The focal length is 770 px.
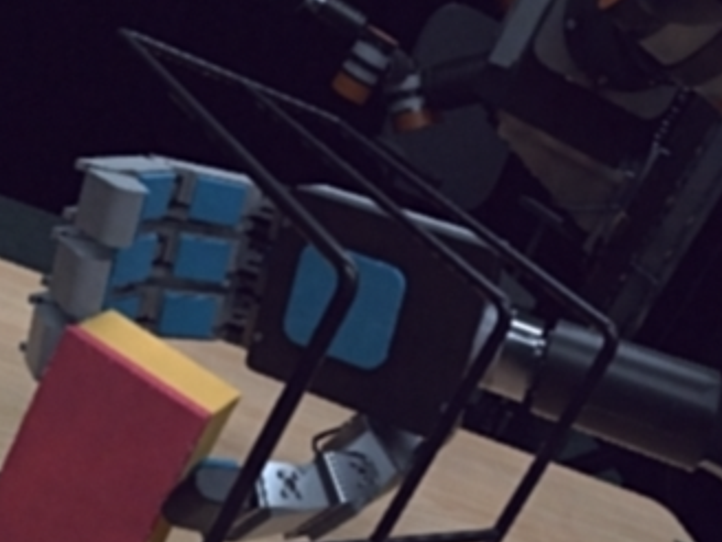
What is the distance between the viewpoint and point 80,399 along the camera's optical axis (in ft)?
1.03

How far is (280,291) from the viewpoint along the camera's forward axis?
0.40 meters

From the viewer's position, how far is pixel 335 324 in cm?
15.8

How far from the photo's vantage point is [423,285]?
1.234 ft

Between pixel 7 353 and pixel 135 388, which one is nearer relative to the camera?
pixel 135 388

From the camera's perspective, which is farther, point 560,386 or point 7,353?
point 7,353

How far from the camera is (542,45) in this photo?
0.90 metres

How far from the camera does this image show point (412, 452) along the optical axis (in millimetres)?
415

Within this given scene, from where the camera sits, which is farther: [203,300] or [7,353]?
[7,353]

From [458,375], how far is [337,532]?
0.22 metres

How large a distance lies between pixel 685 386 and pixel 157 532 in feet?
0.77

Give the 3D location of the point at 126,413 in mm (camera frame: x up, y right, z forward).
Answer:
(-54, -90, 311)

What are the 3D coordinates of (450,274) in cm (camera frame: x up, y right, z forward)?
(-0.1, 4.4, 37.1)

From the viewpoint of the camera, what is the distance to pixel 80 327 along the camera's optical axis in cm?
31.7

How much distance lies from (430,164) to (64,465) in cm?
194.8

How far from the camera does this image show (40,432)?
323 millimetres

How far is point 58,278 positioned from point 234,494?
0.20 metres

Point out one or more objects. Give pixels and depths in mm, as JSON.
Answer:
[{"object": "black wire rack", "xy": [331, 250], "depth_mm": 160}]
